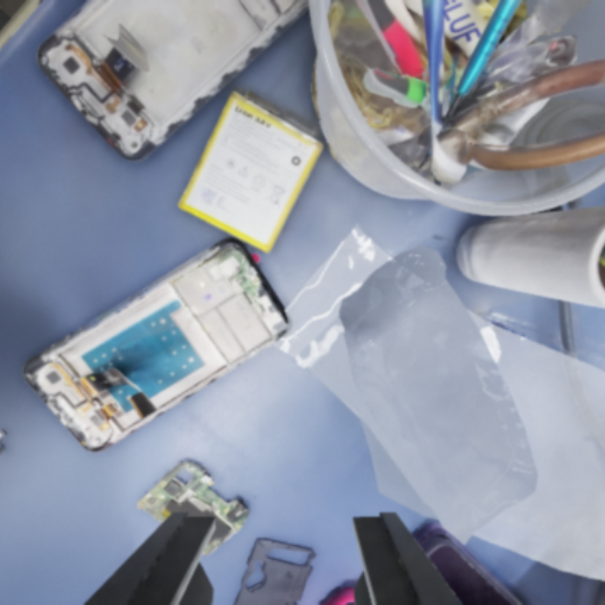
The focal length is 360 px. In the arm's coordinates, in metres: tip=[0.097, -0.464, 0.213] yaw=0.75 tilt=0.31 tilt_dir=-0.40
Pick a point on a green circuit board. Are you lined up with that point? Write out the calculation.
Green circuit board: at (182, 502)
Where the gripper would land: (268, 370)
Error right in the image ≈ -0.059 m
Error up in the image ≈ -0.090 m
Image right, in the arm's axes = (cos(yaw), sin(yaw)) = (cos(0.75), sin(0.75)) = (0.732, 0.682)
Image up, in the arm's axes = (-sin(yaw), cos(yaw)) = (-0.682, 0.732)
Move = error right * image right + error up * image up = -0.059 * (0.732, 0.682) + (-0.090) * (-0.682, 0.732) = (0.018, -0.106) m
New position = tip + move = (0.097, -0.464) + (0.018, -0.106) = (0.115, -0.570) m
Distance to move = sqrt(0.018^2 + (-0.106)^2) = 0.108 m
Lined up (within 0.02 m)? 0.108 >= 0.02, so no
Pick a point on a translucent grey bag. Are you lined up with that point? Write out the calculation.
Translucent grey bag: at (426, 353)
Where the gripper would land: (268, 370)
Error right in the image ≈ 0.093 m
Error up in the image ≈ 0.019 m
Image right, in the arm's axes = (cos(yaw), sin(yaw)) = (cos(0.75), sin(0.75)) = (0.732, 0.682)
Image up, in the arm's axes = (-sin(yaw), cos(yaw)) = (-0.682, 0.732)
Move = error right * image right + error up * image up = 0.093 * (0.732, 0.682) + 0.019 * (-0.682, 0.732) = (0.055, 0.077) m
New position = tip + move = (0.097, -0.464) + (0.055, 0.077) = (0.152, -0.387) m
Distance to move = sqrt(0.055^2 + 0.077^2) = 0.095 m
Lined up (within 0.02 m)? 0.095 >= 0.02, so no
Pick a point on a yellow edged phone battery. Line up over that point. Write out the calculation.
Yellow edged phone battery: at (266, 156)
Where the gripper would land: (268, 370)
Error right in the image ≈ 0.002 m
Error up in the image ≈ 0.134 m
Image right, in the arm's axes = (cos(yaw), sin(yaw)) = (cos(0.75), sin(0.75)) = (0.732, 0.682)
Image up, in the arm's axes = (-sin(yaw), cos(yaw)) = (-0.682, 0.732)
Move = error right * image right + error up * image up = 0.002 * (0.732, 0.682) + 0.134 * (-0.682, 0.732) = (-0.090, 0.099) m
New position = tip + move = (0.097, -0.464) + (-0.090, 0.099) = (0.007, -0.365) m
Distance to move = sqrt((-0.090)^2 + 0.099^2) = 0.134 m
Lined up before moving (within 0.02 m)? 0.134 >= 0.02, so no
